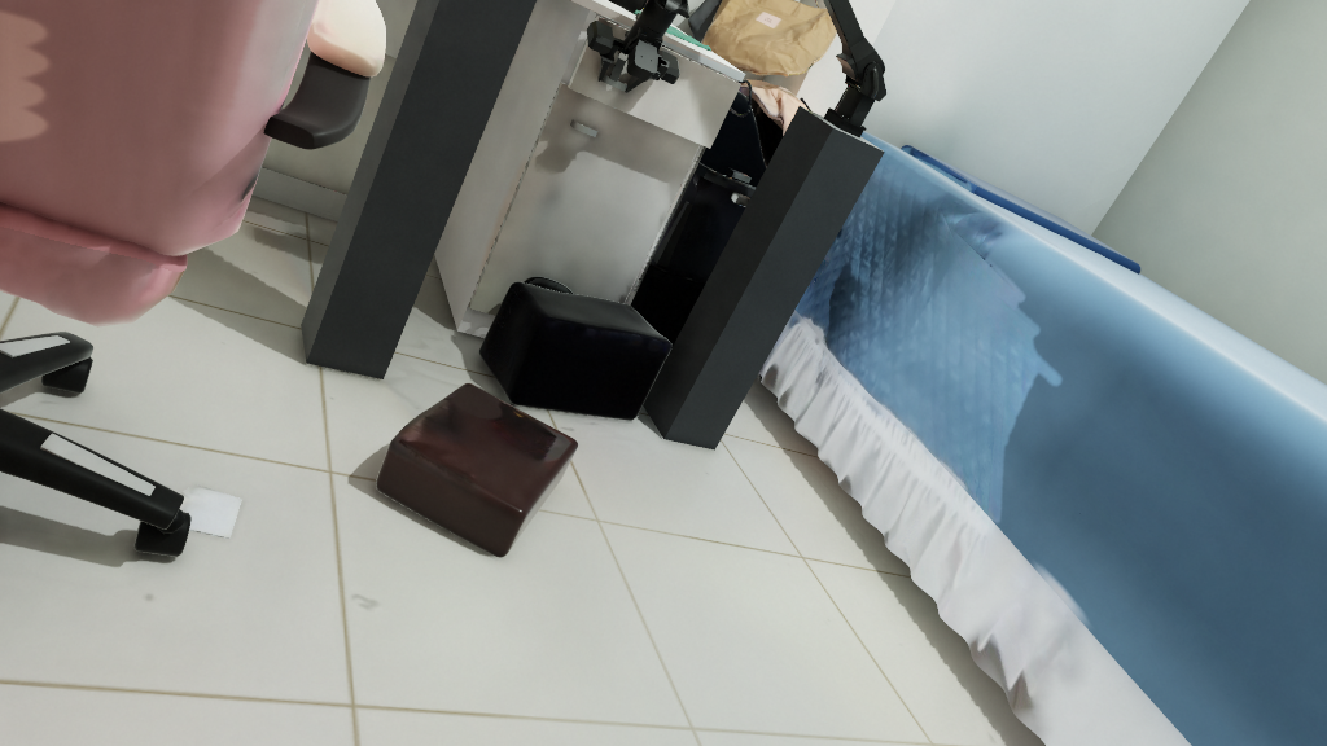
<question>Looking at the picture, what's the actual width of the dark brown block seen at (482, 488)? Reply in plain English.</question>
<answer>From the image, the width of the dark brown block seen at (482, 488) is estimated at 0.8 ft.</answer>
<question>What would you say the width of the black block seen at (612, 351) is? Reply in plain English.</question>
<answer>The width across the black block seen at (612, 351) works out to 1.2 ft.</answer>
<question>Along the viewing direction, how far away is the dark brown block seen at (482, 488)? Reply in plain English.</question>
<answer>The dark brown block seen at (482, 488) has a depth from the camera of 4.7 ft.</answer>
